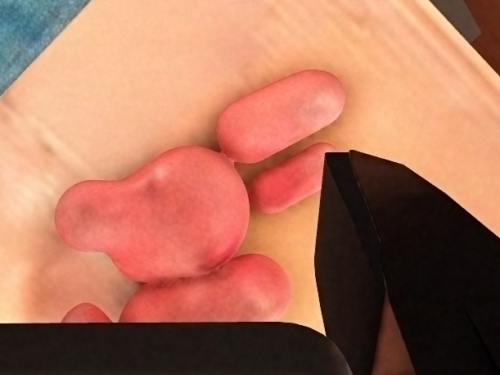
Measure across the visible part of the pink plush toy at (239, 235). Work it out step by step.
Actual size ≈ 4.1 cm
Edges: (193, 145), (281, 315)
Apparent size = √((281 - 193)² + (315 - 145)²) = 191 px
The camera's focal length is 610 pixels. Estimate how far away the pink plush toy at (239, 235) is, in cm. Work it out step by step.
Distance = focal length · actual size / apparent size = 610 · 4.1 / 191 = 13.1 cm
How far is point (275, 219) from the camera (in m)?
0.156
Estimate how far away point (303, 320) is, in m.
0.160
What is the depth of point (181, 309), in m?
0.131
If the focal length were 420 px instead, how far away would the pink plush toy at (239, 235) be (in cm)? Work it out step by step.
Distance = focal length · actual size / apparent size = 420 · 4.1 / 191 = 9.0 cm
